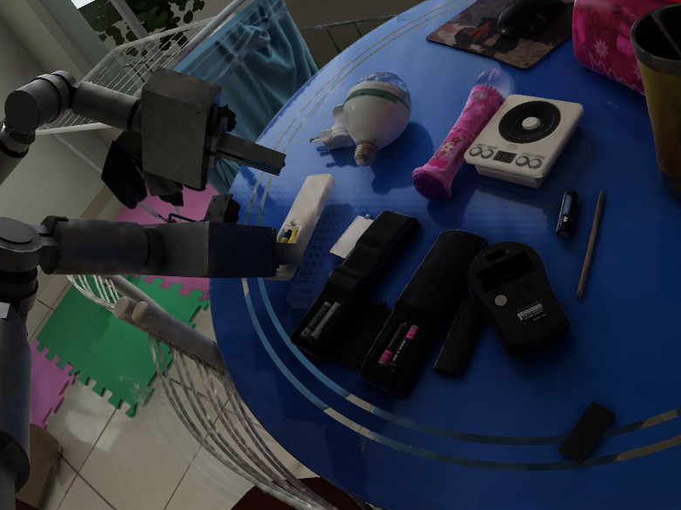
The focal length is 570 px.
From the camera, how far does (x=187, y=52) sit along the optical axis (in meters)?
0.968

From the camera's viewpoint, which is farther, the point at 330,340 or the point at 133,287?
the point at 133,287

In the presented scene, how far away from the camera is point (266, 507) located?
98.6 centimetres

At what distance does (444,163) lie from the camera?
58.3 centimetres

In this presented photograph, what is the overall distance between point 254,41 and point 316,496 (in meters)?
1.034

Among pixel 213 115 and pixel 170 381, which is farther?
pixel 213 115

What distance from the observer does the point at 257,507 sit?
0.994m

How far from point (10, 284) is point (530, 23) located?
0.696 meters

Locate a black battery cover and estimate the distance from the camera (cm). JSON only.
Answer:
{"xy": [470, 329], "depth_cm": 47.9}

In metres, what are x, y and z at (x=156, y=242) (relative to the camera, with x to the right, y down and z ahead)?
(-0.152, -0.010, 0.457)

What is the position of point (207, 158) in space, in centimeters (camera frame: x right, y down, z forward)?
(-16.2, -11.5, 67.2)

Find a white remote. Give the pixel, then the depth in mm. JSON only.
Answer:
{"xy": [310, 211], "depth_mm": 639}

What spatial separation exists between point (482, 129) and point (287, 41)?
833 mm

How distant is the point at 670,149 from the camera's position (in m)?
0.418

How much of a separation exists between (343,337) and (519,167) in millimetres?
241

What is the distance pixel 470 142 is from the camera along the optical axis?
0.602 m

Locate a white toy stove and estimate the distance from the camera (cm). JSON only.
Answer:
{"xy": [525, 123], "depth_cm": 57.7}

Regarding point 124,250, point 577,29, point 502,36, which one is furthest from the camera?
point 502,36

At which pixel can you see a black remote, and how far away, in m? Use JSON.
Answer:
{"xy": [429, 313], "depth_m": 0.498}

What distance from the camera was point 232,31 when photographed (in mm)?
1210

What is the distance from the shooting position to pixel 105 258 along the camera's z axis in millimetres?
412
